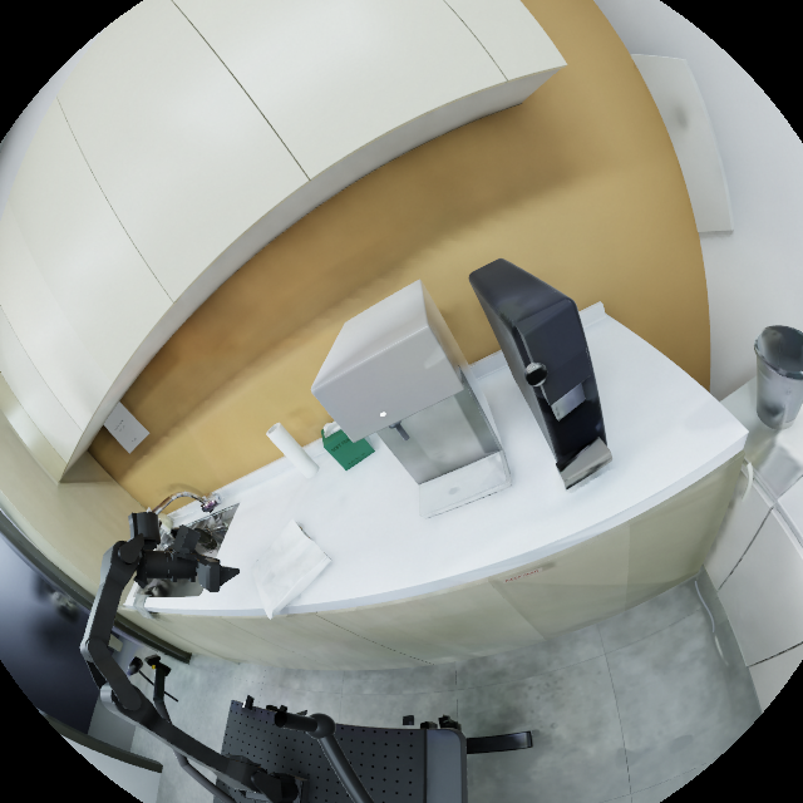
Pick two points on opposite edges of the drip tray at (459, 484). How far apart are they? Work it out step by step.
Physical size ≈ 19.9 cm
Endpoints: (419, 501), (503, 466)
Apparent size = √((503 - 419)² + (501 - 466)²) = 91 px
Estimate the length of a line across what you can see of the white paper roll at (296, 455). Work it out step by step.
Physical size ≈ 22.2 cm
Endpoints: (271, 426), (314, 475)
Apparent size = √((314 - 271)² + (475 - 426)²) = 65 px
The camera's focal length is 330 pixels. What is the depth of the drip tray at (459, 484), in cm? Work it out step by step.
Depth = focal length · physical size / apparent size = 330 · 19.9 / 91 = 72.2 cm
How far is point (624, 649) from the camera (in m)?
0.739
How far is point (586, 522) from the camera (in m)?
0.475
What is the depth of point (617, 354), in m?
0.725
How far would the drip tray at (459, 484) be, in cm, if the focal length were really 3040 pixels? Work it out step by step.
Depth = focal length · physical size / apparent size = 3040 · 19.9 / 91 = 664.8 cm
